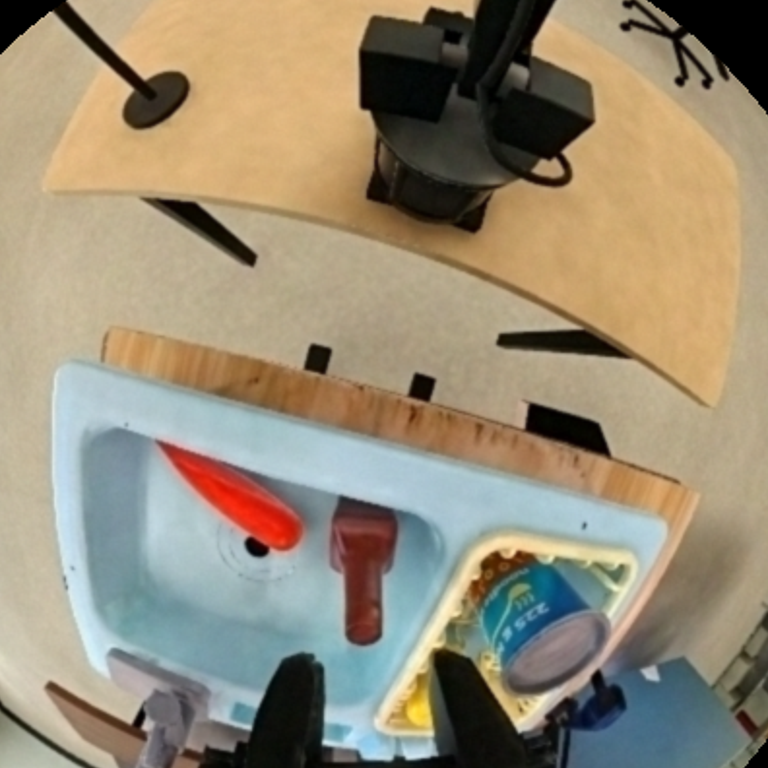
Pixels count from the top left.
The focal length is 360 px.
Prompt: Which one is closer to the fingertips here, the yellow dish rack at <505, 544> or the blue clamp at <586, 718>?
Response: yellow dish rack

Prompt: Say whether the arm needs to shift left or right to align with the orange red carrot at <239, 495>.
Response: left

Prompt: sideways + vertical offset from gripper axis to pixel <291, 491>
I need it in centimeters. A rough figure will do. Leave out the unit. Positive means left and up.
Response: (5, 2)

